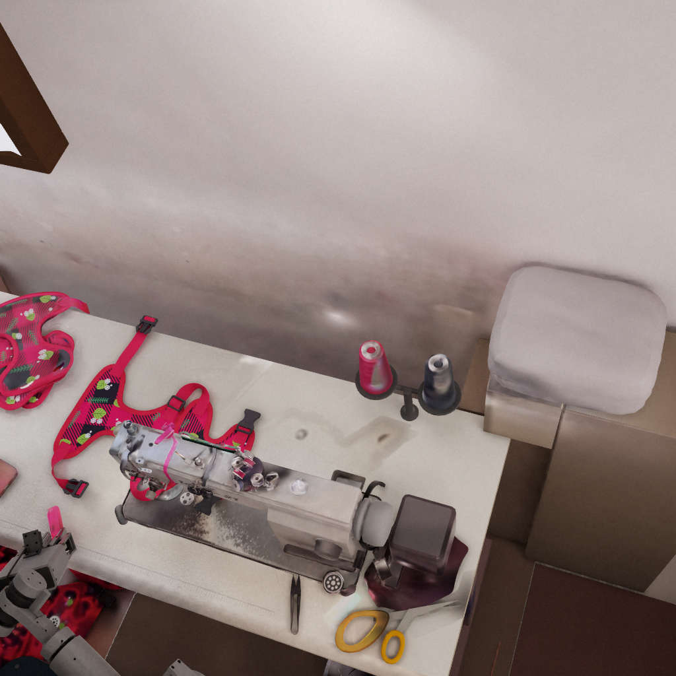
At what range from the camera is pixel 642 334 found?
4.434 feet

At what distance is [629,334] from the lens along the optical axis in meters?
1.353

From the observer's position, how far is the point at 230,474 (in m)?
1.404

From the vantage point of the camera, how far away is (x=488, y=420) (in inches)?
61.76

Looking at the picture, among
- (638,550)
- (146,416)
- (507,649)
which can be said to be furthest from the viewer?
(507,649)

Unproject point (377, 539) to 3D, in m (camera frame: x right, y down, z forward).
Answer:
(0.064, 0.320, 1.354)

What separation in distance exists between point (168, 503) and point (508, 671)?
102.6 centimetres

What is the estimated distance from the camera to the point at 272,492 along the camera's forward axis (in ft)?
4.526

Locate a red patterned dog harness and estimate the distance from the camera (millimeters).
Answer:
[82,422], 1728 millimeters

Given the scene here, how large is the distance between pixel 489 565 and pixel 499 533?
0.088 m

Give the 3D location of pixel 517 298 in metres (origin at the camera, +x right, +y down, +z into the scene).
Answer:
(0.298, -0.065, 1.413)

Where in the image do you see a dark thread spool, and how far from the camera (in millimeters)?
[434, 389], 1484 millimeters

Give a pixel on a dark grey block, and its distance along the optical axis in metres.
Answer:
(430, 529), 1.419 metres

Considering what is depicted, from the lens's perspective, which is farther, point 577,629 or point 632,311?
point 577,629

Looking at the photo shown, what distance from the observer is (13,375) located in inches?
70.25

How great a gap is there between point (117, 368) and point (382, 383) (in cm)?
59.3

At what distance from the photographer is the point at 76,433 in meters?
1.717

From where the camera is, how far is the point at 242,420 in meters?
1.680

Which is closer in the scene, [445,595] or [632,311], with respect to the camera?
[632,311]

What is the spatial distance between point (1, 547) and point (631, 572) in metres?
1.678
